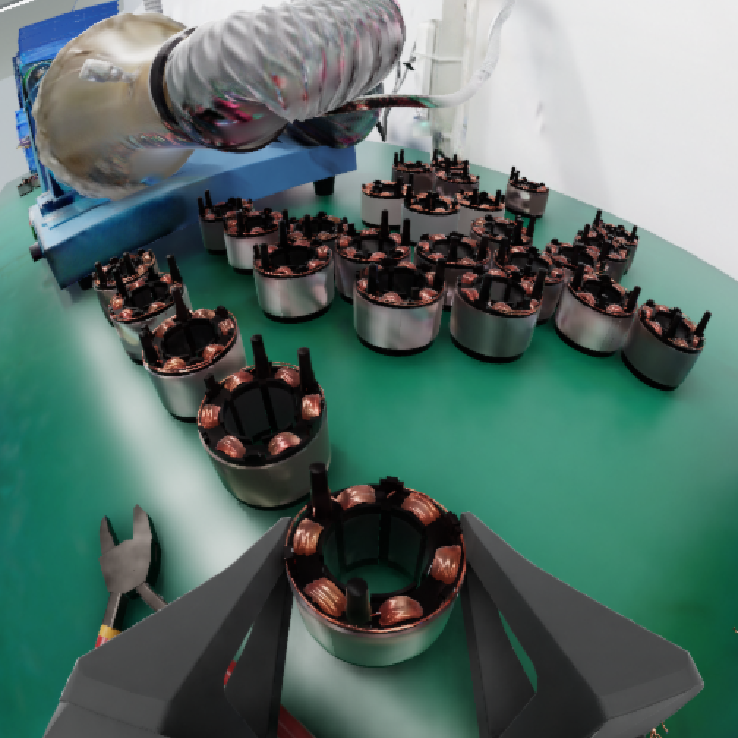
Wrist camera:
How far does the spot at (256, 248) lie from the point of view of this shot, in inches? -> about 9.1 in
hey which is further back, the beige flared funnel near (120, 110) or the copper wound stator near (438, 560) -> the beige flared funnel
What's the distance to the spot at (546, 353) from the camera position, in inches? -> about 8.8 in
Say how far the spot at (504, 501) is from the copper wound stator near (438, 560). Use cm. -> about 6.9 cm
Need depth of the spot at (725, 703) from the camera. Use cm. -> about 7.0 cm
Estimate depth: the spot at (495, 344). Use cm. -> about 20.5 cm
